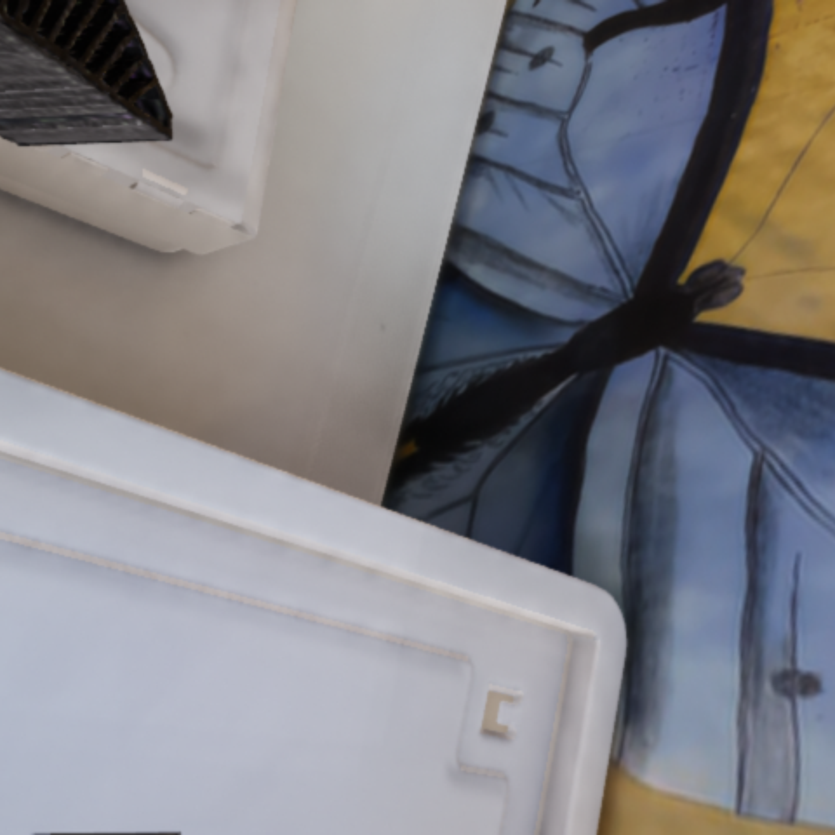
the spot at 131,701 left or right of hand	left
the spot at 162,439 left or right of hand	left
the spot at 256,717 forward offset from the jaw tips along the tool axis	19 centimetres
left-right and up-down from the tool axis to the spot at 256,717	left: 6 centimetres, down: 9 centimetres
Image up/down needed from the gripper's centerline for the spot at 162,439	up
